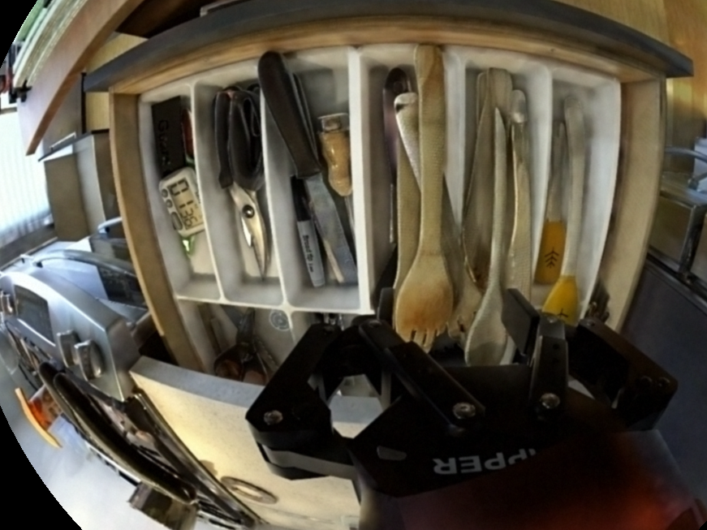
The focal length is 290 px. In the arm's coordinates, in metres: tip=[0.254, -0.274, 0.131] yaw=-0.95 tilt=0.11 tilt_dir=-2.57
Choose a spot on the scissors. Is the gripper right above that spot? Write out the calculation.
Scissors: at (232, 148)
Going straight down, the gripper lands at: (431, 239)
Offset right in the picture ≈ -0.211 m
Offset up in the picture ≈ 0.083 m
Picture right, in the arm's axes = (cos(yaw), sin(yaw)) = (cos(-0.95), sin(-0.95)) = (0.582, -0.813)
Picture up, in the arm's axes = (-sin(yaw), cos(yaw)) = (0.813, 0.582)
Move = offset right × picture right + offset up × picture up = -0.211 × (0.582, -0.813) + 0.083 × (0.813, 0.582) = (-0.055, 0.220) m
Goal = tip + move = (0.254, -0.274) + (-0.055, 0.220) = (0.199, -0.054) m
Distance to move = √((-0.055)² + 0.220²) = 0.227 m
Lined up (within 0.02 m)? 0.227 ≥ 0.02, so no
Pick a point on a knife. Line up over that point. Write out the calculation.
Knife: at (303, 157)
Going straight down, the gripper lands at: (431, 239)
Offset right in the picture ≈ -0.123 m
Offset up in the picture ≈ 0.070 m
Picture right, in the arm's axes = (cos(yaw), sin(yaw)) = (cos(-0.95), sin(-0.95)) = (0.582, -0.813)
Picture up, in the arm's axes = (-sin(yaw), cos(yaw)) = (0.813, 0.582)
Move = offset right × picture right + offset up × picture up = -0.123 × (0.582, -0.813) + 0.070 × (0.813, 0.582) = (-0.015, 0.141) m
Goal = tip + move = (0.254, -0.274) + (-0.015, 0.141) = (0.239, -0.133) m
Distance to move = √((-0.015)² + 0.141²) = 0.142 m
Lined up to begin with (within 0.02 m)? 0.142 ≥ 0.02, so no
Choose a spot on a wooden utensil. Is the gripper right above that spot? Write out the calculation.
Wooden utensil: at (427, 299)
Going straight down, the gripper lands at: (431, 239)
Offset right in the picture ≈ 0.000 m
Offset up in the picture ≈ -0.062 m
Picture right, in the arm's axes = (cos(yaw), sin(yaw)) = (cos(-0.95), sin(-0.95)) = (0.582, -0.813)
Picture up, in the arm's axes = (-sin(yaw), cos(yaw)) = (0.813, 0.582)
Move = offset right × picture right + offset up × picture up = 0.000 × (0.582, -0.813) + (-0.062) × (0.813, 0.582) = (-0.050, -0.036) m
Goal = tip + move = (0.254, -0.274) + (-0.050, -0.036) = (0.204, -0.310) m
Distance to move = √((-0.050)² + (-0.036)²) = 0.062 m
Lined up (within 0.02 m)? 0.062 ≥ 0.02, so no
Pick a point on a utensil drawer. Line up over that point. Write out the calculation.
Utensil drawer: at (449, 6)
Going straight down, the gripper lands at: (431, 239)
Offset right in the picture ≈ 0.003 m
Offset up in the picture ≈ 0.192 m
Picture right, in the arm's axes = (cos(yaw), sin(yaw)) = (cos(-0.95), sin(-0.95)) = (0.582, -0.813)
Picture up, in the arm's axes = (-sin(yaw), cos(yaw)) = (0.813, 0.582)
Move = offset right × picture right + offset up × picture up = 0.003 × (0.582, -0.813) + 0.192 × (0.813, 0.582) = (0.158, 0.109) m
Goal = tip + move = (0.254, -0.274) + (0.158, 0.109) = (0.412, -0.165) m
Distance to move = √(0.158² + 0.109²) = 0.192 m
Lined up to begin with (within 0.02 m)? 0.192 ≥ 0.02, so no
